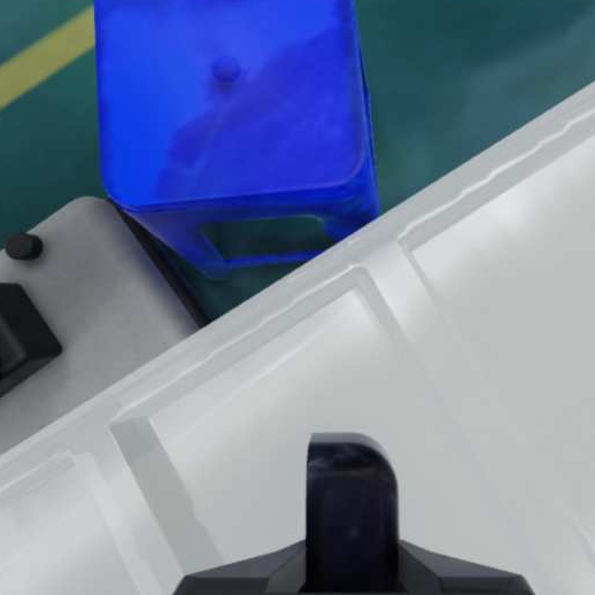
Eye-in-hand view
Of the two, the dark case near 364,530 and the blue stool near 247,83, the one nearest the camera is the dark case.
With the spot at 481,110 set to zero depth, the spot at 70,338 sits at -129 millimeters.
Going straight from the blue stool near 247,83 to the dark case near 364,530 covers 413 millimeters.
